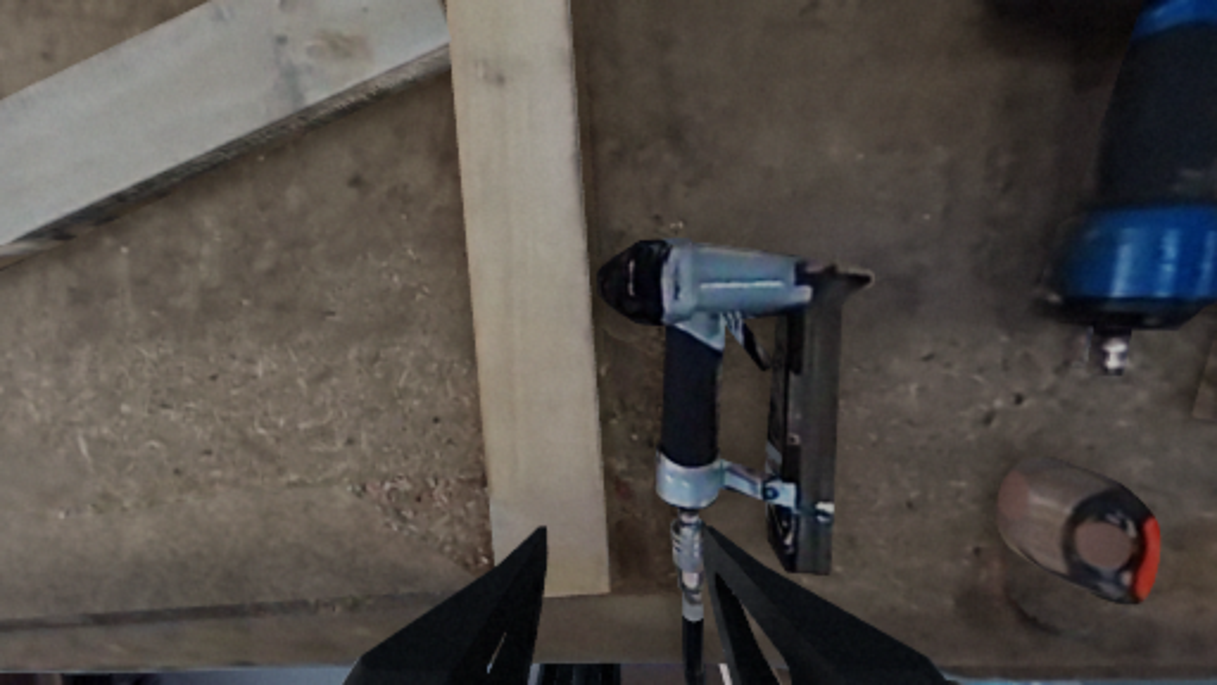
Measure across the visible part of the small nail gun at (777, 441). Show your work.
Physical span ≈ 21.9 cm
Opposite edges: (725, 245), (813, 575)
Span in pixels = √((813 − 725)² + (575 − 245)²) = 342 px
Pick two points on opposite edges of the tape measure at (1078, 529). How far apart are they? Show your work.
Physical span ≈ 7.2 cm
Opposite edges: (1058, 577), (1102, 475)
Span in pixels = √((1102 − 1058)² + (577 − 475)²) = 111 px
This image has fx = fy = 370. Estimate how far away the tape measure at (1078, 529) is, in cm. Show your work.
Distance = focal length × physical span / span in pixels = 370 × 7.2 / 111 = 24.0 cm
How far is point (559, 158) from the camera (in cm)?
23.5
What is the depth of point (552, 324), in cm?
24.5
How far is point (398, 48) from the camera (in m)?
0.231
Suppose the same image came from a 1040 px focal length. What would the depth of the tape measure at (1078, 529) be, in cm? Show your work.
Distance = focal length × physical span / span in pixels = 1040 × 7.2 / 111 = 67.5 cm
